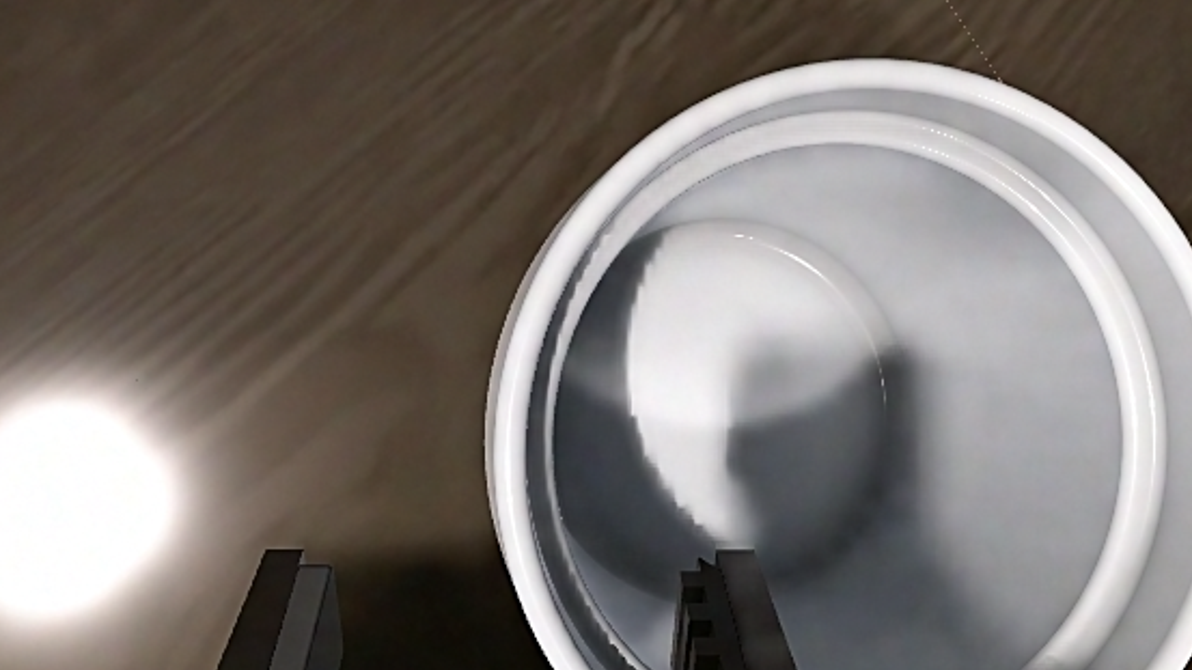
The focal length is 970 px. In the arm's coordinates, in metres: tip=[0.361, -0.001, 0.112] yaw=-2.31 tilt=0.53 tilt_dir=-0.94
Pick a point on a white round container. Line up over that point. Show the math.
White round container: pixel (869, 238)
Spot straight below the gripper: (469, 492)
Offset right in the picture ≈ 0.061 m
Offset up in the picture ≈ 0.042 m
Picture right, in the arm's axes = (cos(yaw), sin(yaw)) = (cos(-2.31), sin(-2.31)) = (-0.674, -0.739)
Picture up, in the arm's axes = (-sin(yaw), cos(yaw)) = (0.739, -0.674)
Move = offset right · picture right + offset up · picture up = 0.061 · (-0.674, -0.739) + 0.042 · (0.739, -0.674) = (-0.010, -0.073) m
Target = tip + move = (0.361, -0.001) + (-0.010, -0.073) = (0.351, -0.074) m
Length of the move = √((-0.010)² + (-0.073)²) = 0.074 m
Lined up already (within 0.02 m)? 0.074 ≥ 0.02, so no
